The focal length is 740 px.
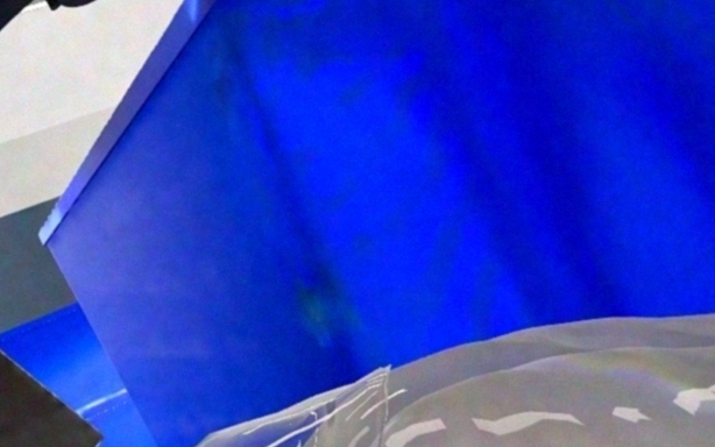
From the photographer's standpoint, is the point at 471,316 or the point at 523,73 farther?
the point at 523,73

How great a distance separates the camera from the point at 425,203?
1.426ft

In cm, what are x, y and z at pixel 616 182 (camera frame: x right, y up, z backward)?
(17.1, 2.7, -51.9)

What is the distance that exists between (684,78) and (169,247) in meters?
0.403

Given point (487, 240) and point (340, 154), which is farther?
point (487, 240)

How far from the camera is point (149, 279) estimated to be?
0.657m

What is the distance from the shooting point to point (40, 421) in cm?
14.7

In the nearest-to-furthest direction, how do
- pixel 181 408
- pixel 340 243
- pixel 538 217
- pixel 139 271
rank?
pixel 340 243 < pixel 538 217 < pixel 139 271 < pixel 181 408

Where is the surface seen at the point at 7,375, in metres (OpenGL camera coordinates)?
(-0.074, -0.032, -0.148)

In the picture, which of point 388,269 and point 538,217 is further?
point 538,217

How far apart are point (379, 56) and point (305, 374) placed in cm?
19.6

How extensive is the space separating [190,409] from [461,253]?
0.392m

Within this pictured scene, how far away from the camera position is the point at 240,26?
38.9 centimetres

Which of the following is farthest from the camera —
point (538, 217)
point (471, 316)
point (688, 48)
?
point (688, 48)

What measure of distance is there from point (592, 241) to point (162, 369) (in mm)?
451

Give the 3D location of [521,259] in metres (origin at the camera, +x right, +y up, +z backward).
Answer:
(0.099, -0.022, -0.467)

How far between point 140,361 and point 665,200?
0.557 meters

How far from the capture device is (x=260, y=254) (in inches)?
17.78

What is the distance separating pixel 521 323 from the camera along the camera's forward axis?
0.460 metres

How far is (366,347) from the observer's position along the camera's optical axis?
15.84 inches

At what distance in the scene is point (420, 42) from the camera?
1.470 ft

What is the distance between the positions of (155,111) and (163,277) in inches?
6.79

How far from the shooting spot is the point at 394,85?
0.434 meters
